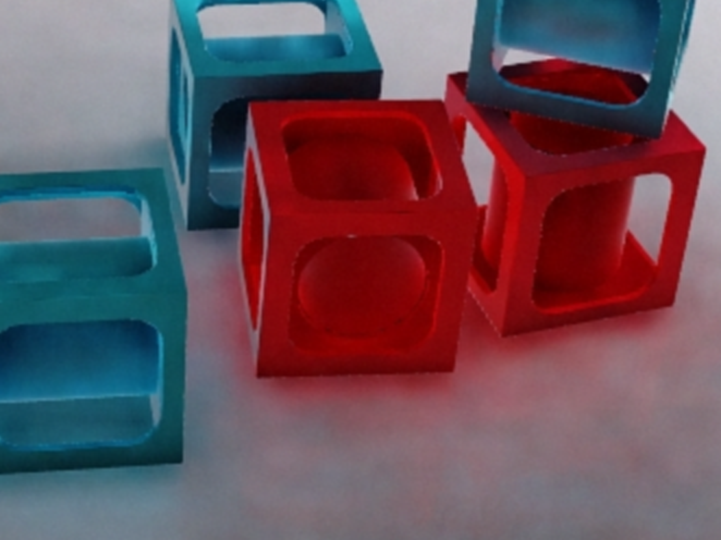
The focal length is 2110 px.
**Which one is less deep in the scene, the red cube at [393, 262] or the turquoise cube at [18, 321]?**
That's the turquoise cube.

**Looking at this photo, what's the depth of the point at [556, 162]? I need it in cm.**
Maybe 46.5cm.

**How far into the scene is the point at [35, 379], counting from the camera? I need it in cm.**
Roughly 43.1cm.

**For the point at [59, 149] and the point at [425, 253], which is farther from the camera?**
I'd go with the point at [59, 149].

